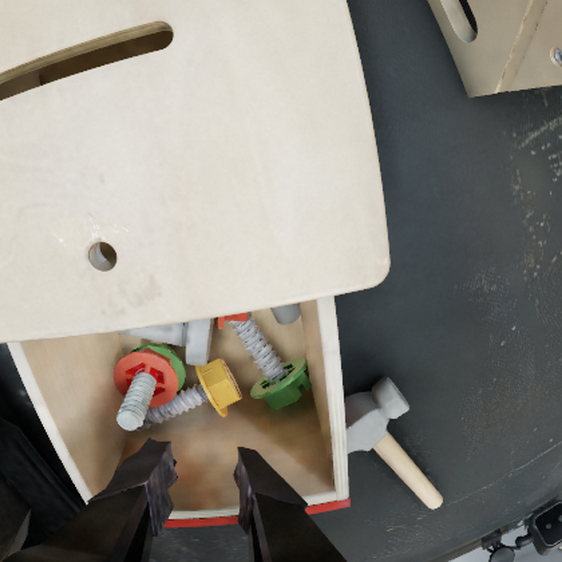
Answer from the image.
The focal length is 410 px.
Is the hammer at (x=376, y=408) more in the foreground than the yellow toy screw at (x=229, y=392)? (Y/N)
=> N
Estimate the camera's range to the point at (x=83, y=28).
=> 7.9 cm
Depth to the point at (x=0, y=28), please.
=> 7.5 cm
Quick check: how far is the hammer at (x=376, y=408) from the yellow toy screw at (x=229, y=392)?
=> 9.2 cm
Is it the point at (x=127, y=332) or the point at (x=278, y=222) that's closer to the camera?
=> The point at (x=278, y=222)
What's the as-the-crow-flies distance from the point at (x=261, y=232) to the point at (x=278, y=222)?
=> 0.5 cm
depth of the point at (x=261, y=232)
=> 10.1 cm
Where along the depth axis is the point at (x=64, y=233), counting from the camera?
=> 9.6 cm
